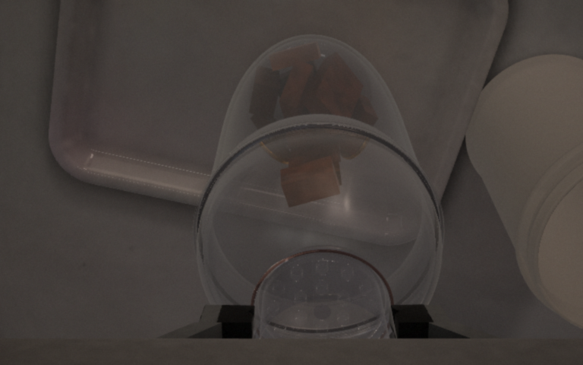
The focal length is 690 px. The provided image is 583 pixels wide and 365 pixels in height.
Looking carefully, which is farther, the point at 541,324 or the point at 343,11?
the point at 541,324

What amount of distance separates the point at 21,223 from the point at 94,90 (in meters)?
0.11

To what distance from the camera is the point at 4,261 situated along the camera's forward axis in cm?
45.9

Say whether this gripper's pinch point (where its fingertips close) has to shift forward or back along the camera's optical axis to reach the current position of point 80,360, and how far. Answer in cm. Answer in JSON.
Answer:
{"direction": "back", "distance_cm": 6.6}

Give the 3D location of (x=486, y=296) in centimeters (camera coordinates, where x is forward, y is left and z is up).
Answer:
(46.9, -13.2, -7.7)

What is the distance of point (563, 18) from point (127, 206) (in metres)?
0.28

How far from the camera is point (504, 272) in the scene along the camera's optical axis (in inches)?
18.14

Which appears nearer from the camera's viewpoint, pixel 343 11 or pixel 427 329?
pixel 427 329

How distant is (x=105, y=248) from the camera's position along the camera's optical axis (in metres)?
0.46

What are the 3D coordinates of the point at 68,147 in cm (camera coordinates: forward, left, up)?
(41.2, 13.3, 2.1)

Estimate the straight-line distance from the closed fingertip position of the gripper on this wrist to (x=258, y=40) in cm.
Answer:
22.4

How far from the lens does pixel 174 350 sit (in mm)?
146

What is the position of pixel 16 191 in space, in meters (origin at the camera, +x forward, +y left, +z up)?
(0.437, 0.174, -0.006)

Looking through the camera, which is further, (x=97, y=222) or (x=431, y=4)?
(x=97, y=222)

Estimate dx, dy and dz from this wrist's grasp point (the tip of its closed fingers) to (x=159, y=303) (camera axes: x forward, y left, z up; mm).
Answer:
(266, 100, -39)

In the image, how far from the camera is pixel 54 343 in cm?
14.9

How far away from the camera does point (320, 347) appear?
5.78 inches

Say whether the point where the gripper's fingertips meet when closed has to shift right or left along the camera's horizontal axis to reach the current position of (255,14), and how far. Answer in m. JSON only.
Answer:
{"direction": "left", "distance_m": 0.029}

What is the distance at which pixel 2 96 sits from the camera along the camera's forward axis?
410mm

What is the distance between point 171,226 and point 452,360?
326mm

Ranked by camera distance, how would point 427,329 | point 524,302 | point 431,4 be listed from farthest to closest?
point 524,302 > point 431,4 > point 427,329

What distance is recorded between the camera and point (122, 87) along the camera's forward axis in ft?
1.33

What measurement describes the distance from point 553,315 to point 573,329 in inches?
0.78

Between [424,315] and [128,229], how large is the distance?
293mm

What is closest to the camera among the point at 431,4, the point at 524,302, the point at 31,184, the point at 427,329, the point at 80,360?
the point at 80,360

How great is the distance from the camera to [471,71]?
38.9 centimetres

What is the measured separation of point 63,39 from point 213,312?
24.3cm
